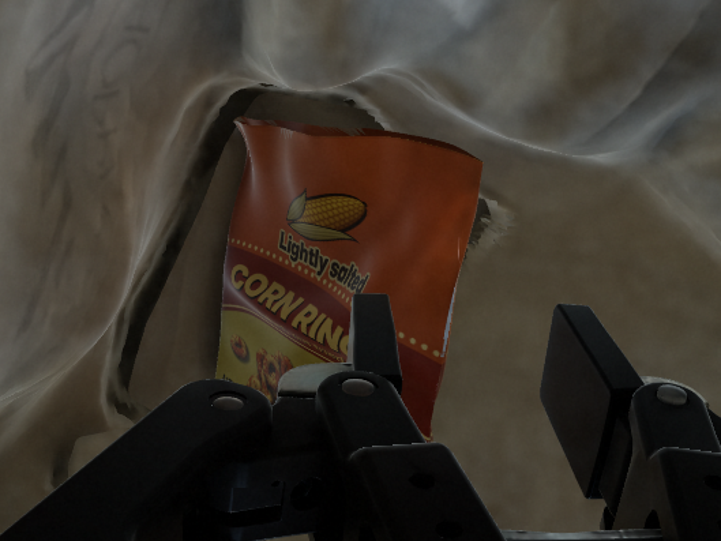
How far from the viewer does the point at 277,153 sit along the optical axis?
0.826ft

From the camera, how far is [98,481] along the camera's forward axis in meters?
0.097

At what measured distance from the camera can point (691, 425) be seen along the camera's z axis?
0.120 meters

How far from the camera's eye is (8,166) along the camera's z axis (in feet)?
0.473

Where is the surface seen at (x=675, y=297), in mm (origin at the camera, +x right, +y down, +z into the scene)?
(90, 8, 240)

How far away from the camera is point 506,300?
319mm

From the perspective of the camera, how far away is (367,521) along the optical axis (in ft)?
0.320

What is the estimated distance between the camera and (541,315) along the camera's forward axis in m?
0.302

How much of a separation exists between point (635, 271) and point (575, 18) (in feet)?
0.372

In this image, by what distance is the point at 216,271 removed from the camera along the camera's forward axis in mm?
301

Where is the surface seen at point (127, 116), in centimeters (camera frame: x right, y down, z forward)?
(-5.6, -3.8, 20.6)

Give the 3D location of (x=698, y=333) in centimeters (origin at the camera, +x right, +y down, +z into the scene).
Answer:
(9.4, 1.7, 23.2)

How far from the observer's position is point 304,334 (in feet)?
0.794
